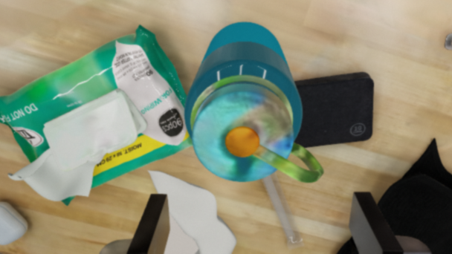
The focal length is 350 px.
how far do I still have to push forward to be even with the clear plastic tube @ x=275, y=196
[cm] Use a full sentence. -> Moving straight along its axis, the tool tip reaches the level of the clear plastic tube @ x=275, y=196 after 25.6 centimetres.
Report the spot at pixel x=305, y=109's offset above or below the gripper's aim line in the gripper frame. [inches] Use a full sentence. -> In the tool frame, the vertical correction needed to align with the spot at pixel x=305, y=109 is 2.3 inches down.
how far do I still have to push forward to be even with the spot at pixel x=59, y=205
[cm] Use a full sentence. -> Moving straight along its axis, the tool tip reaches the level of the spot at pixel x=59, y=205 after 27.0 centimetres.
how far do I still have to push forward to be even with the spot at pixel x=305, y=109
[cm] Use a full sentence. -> Moving straight along its axis, the tool tip reaches the level of the spot at pixel x=305, y=109 after 24.9 centimetres.
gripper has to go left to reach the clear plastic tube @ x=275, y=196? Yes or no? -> No
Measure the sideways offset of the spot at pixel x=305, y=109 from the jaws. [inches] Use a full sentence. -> The off-center distance of the spot at pixel x=305, y=109 from the gripper centerline is 2.8 inches right.
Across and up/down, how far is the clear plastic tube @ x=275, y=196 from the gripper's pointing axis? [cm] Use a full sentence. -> The alignment correction needed for the clear plastic tube @ x=275, y=196 in gripper coordinates is 3.7 centimetres right and 19.4 centimetres down.
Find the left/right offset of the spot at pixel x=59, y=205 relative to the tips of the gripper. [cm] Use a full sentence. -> Relative to the jaws, the side-to-side position of the spot at pixel x=59, y=205 is 27.5 centimetres left.
